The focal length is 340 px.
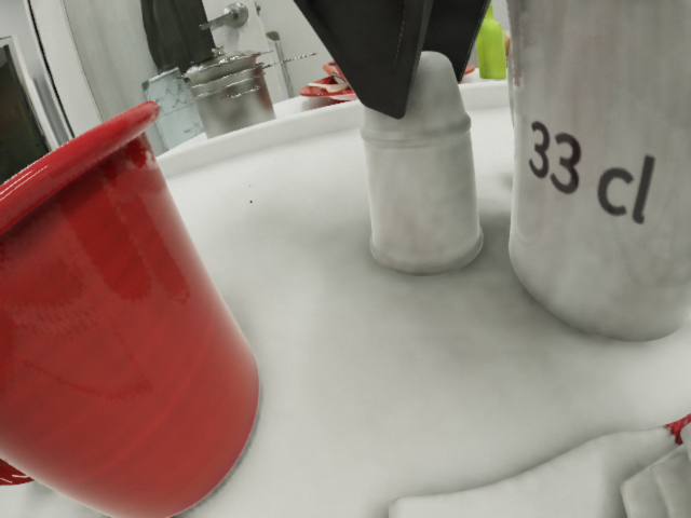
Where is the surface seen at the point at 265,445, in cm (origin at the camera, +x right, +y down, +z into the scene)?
(-2.1, 4.9, 7.8)

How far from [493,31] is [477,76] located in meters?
0.087

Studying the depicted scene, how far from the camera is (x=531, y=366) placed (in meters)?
0.079

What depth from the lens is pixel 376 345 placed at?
9.7cm

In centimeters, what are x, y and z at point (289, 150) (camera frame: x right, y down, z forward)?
(-4.6, -9.1, 27.2)

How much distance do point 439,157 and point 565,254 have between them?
0.045m

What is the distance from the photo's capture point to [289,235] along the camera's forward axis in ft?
0.515

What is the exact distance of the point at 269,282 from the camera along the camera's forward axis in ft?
0.434

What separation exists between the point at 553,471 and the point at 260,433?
2.81 inches

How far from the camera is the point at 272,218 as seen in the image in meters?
0.175

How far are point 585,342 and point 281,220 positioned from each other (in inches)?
5.68

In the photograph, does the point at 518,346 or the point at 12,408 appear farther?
the point at 518,346

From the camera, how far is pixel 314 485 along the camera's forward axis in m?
0.067

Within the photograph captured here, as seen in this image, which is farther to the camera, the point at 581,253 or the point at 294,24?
the point at 294,24

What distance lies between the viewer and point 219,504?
0.065 m

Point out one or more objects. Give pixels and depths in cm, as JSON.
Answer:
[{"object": "metal saucepan", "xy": [211, 86], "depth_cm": 31.5}, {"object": "small white shaker", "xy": [424, 179], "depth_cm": 9.8}]

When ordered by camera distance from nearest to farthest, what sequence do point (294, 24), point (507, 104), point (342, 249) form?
point (342, 249) < point (507, 104) < point (294, 24)

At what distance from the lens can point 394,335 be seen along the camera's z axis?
0.325ft
